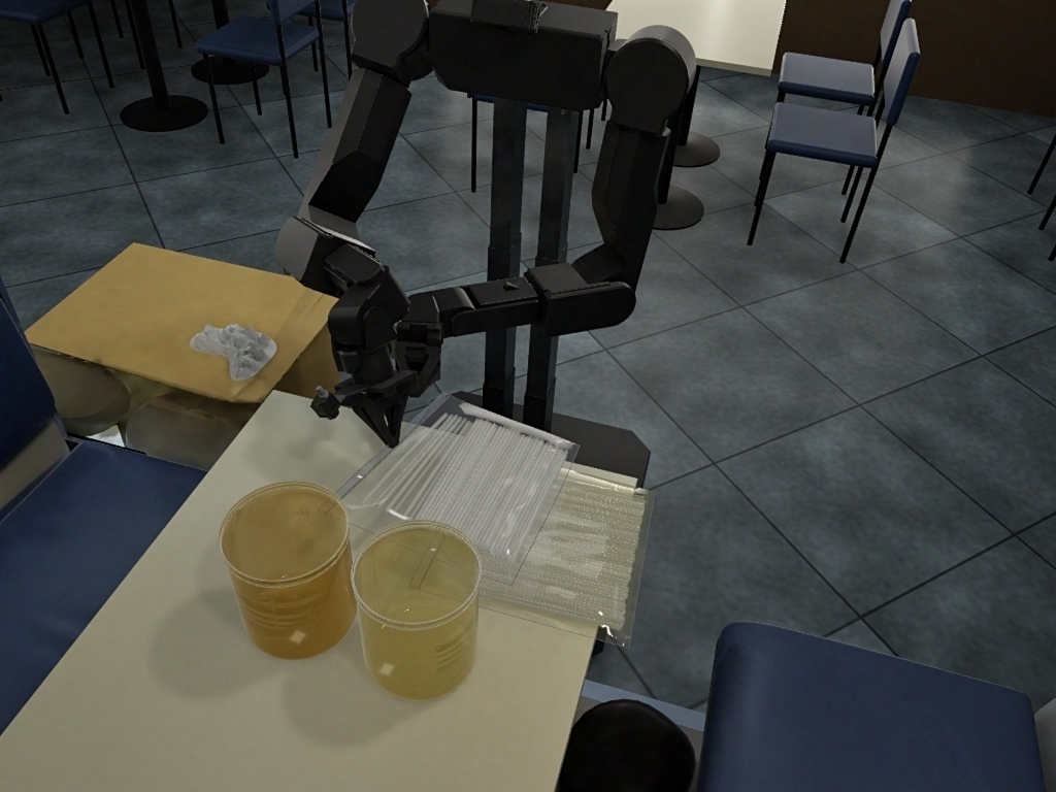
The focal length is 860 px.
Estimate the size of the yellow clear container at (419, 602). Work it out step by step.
Real size ≈ 20.8 cm
Edges: (416, 518), (416, 700)
Apparent size = 700 - 518 = 182 px
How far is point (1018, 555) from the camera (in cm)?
236.6
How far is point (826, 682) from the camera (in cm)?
139.4
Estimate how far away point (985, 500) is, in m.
2.513
